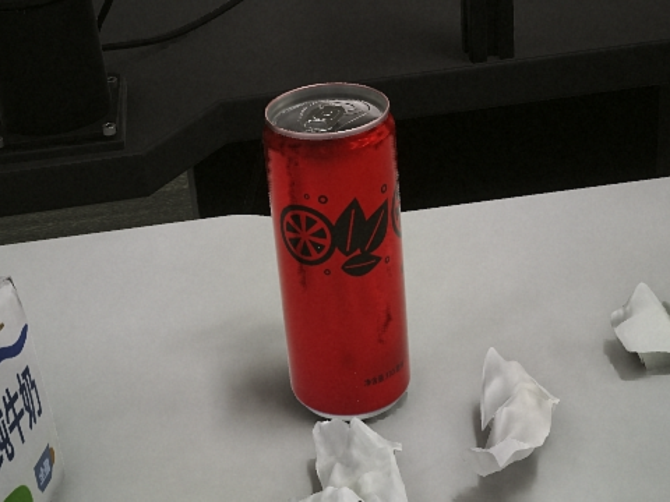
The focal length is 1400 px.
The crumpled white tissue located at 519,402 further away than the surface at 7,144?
no
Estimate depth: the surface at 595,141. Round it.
44in
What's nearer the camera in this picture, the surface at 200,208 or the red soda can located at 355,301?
the red soda can located at 355,301
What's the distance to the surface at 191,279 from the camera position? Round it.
30in
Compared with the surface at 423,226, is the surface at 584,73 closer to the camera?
no
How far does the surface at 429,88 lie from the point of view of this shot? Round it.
37in
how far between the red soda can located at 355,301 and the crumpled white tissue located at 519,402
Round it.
3in
